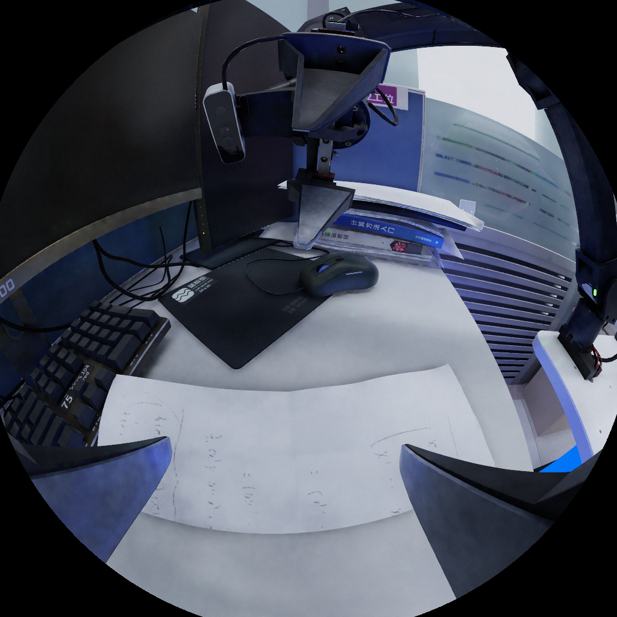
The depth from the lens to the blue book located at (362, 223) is 376 millimeters.
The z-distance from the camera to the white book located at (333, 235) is 403 millimeters.
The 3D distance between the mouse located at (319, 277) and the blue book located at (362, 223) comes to 169 millimeters.
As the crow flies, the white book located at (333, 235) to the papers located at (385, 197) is 128 millimeters.
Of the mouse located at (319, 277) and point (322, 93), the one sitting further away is the mouse located at (319, 277).
